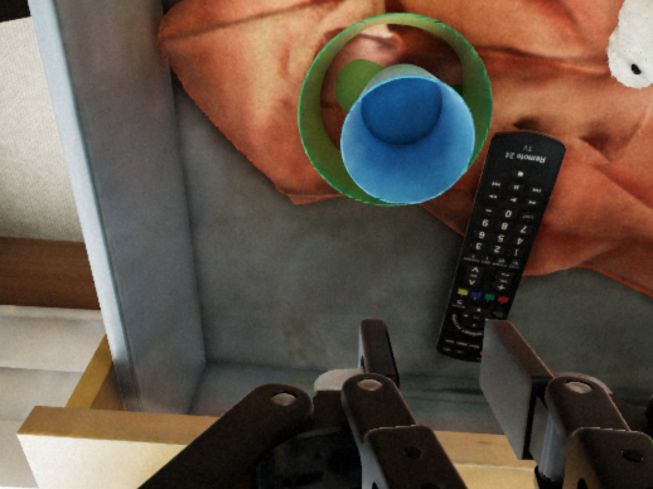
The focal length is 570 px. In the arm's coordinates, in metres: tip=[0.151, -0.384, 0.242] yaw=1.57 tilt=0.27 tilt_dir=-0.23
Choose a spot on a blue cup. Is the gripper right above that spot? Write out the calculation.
Blue cup: at (425, 153)
Where the gripper would land: (396, 97)
Error right in the picture ≈ 0.021 m
Error up in the picture ≈ -0.031 m
Picture right, in the arm's axes = (cos(yaw), sin(yaw)) = (cos(1.57), sin(1.57)) = (0.001, 1.000)
Picture up, in the arm's axes = (-sin(yaw), cos(yaw)) = (-1.000, 0.001)
Move = error right × picture right + error up × picture up = 0.021 × (0.001, 1.000) + (-0.031) × (-1.000, 0.001) = (0.031, 0.021) m
Goal = tip + move = (0.151, -0.384) + (0.031, 0.021) = (0.182, -0.363) m
Length of the move = √(0.031² + 0.021²) = 0.037 m
Lined up (within 0.02 m)? 0.037 ≥ 0.02, so no
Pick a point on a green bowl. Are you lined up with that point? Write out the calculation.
Green bowl: at (483, 100)
Where the gripper would land: (396, 97)
Error right in the picture ≈ 0.053 m
Error up in the picture ≈ 0.007 m
Picture right, in the arm's axes = (cos(yaw), sin(yaw)) = (cos(1.57), sin(1.57)) = (0.001, 1.000)
Picture up, in the arm's axes = (-sin(yaw), cos(yaw)) = (-1.000, 0.001)
Move = error right × picture right + error up × picture up = 0.053 × (0.001, 1.000) + 0.007 × (-1.000, 0.001) = (-0.007, 0.053) m
Goal = tip + move = (0.151, -0.384) + (-0.007, 0.053) = (0.144, -0.331) m
Length of the move = √((-0.007)² + 0.053²) = 0.053 m
Lined up (within 0.02 m)? 0.053 ≥ 0.02, so no
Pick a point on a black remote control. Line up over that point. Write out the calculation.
Black remote control: at (528, 159)
Where the gripper would land: (396, 97)
Error right in the picture ≈ 0.093 m
Error up in the picture ≈ -0.038 m
Picture right, in the arm's axes = (cos(yaw), sin(yaw)) = (cos(1.57), sin(1.57)) = (0.001, 1.000)
Picture up, in the arm's axes = (-sin(yaw), cos(yaw)) = (-1.000, 0.001)
Move = error right × picture right + error up × picture up = 0.093 × (0.001, 1.000) + (-0.038) × (-1.000, 0.001) = (0.038, 0.093) m
Goal = tip + move = (0.151, -0.384) + (0.038, 0.093) = (0.189, -0.291) m
Length of the move = √(0.038² + 0.093²) = 0.100 m
Lined up before the move (within 0.02 m)? 0.100 ≥ 0.02, so no
